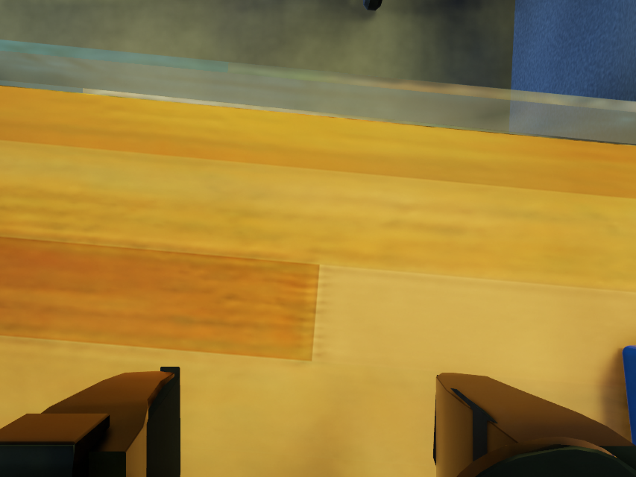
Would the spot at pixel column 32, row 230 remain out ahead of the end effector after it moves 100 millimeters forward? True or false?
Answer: False.
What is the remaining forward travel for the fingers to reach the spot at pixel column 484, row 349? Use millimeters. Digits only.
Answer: 56
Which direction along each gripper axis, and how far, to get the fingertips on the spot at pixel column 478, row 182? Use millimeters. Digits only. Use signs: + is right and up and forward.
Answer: [+57, +59, +61]
